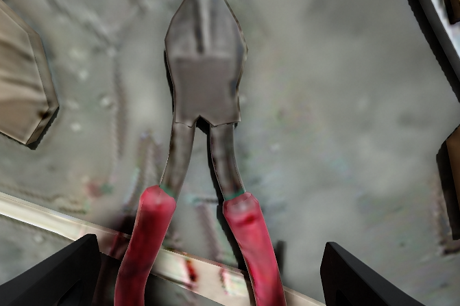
[request] Gripper needs to go left or right to reach point x=400, y=94?
[reply] Right.
[request] Tell me the sideways distance I'd have to cover to line up with the thin pale stick at x=105, y=239.
[reply] Left: 4.9 centimeters.
[request] remaining fingertip advance to the thin pale stick at x=105, y=239?
[reply] 2.9 centimeters.
